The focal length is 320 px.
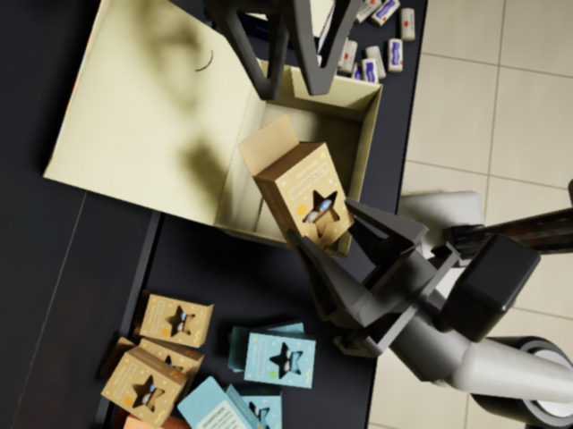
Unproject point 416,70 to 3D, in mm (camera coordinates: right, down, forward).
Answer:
(202, -225, 491)

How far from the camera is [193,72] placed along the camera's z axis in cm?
33.4

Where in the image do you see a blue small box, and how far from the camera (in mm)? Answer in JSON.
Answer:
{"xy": [290, 351], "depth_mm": 363}

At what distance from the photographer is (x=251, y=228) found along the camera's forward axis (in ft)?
1.464

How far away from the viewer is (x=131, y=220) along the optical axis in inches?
15.82

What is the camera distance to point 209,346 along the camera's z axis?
0.421 m

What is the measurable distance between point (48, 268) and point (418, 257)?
306mm

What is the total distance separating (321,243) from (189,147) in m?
0.179

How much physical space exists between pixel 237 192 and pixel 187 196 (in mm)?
103

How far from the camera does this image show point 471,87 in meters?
1.616

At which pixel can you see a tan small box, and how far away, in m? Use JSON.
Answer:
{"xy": [284, 164], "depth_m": 0.229}

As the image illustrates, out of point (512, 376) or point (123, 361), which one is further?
point (123, 361)

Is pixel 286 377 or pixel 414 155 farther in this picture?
pixel 414 155

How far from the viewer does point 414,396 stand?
4.487 ft

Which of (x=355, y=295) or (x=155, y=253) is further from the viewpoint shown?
(x=155, y=253)

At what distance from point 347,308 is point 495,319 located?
82mm

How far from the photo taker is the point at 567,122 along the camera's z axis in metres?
1.573

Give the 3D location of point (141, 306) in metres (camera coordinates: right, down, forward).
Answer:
(-0.198, 0.125, 0.431)

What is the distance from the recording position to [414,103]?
1.606m
